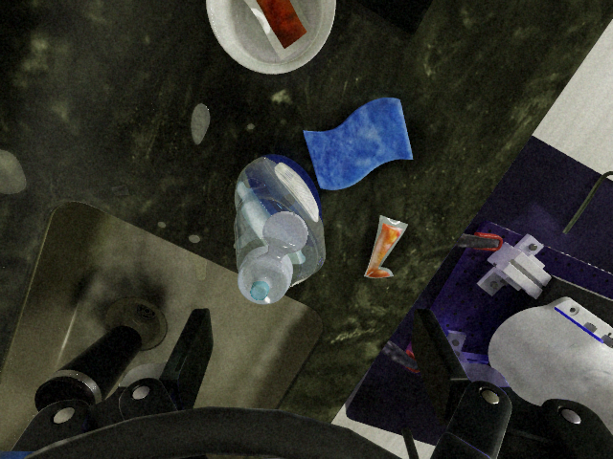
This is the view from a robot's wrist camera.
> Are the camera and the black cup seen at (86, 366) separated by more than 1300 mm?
No
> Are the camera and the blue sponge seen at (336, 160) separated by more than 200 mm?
Yes
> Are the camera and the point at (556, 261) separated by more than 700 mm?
No
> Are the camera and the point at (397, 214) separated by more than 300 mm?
Yes
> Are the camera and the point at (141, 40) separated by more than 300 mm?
Yes
